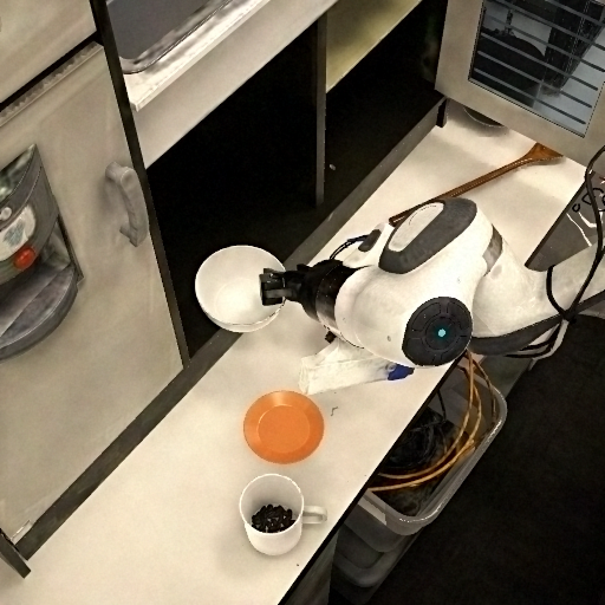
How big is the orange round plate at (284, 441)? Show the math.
Actual size ~ 10.3 cm
Edge pixels: (243, 427), (324, 427)
Size in pixels = 324 - 243 = 81 px
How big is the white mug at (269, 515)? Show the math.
Actual size ~ 7.8 cm
Edge pixels: (248, 534), (300, 490)
Size in pixels = sqrt((300 - 248)**2 + (534 - 490)**2) = 68 px
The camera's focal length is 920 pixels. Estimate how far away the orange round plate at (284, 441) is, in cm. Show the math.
Depth = focal length * actual size / size in pixels = 920 * 10.3 / 81 = 117.0 cm
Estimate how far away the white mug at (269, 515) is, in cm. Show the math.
Depth = focal length * actual size / size in pixels = 920 * 7.8 / 68 = 105.5 cm
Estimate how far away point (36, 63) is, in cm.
64.9
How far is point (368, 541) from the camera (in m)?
1.67
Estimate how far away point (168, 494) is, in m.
1.12
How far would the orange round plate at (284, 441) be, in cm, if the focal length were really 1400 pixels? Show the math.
Depth = focal length * actual size / size in pixels = 1400 * 10.3 / 81 = 178.0 cm
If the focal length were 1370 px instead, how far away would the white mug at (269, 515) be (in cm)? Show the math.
Depth = focal length * actual size / size in pixels = 1370 * 7.8 / 68 = 157.1 cm
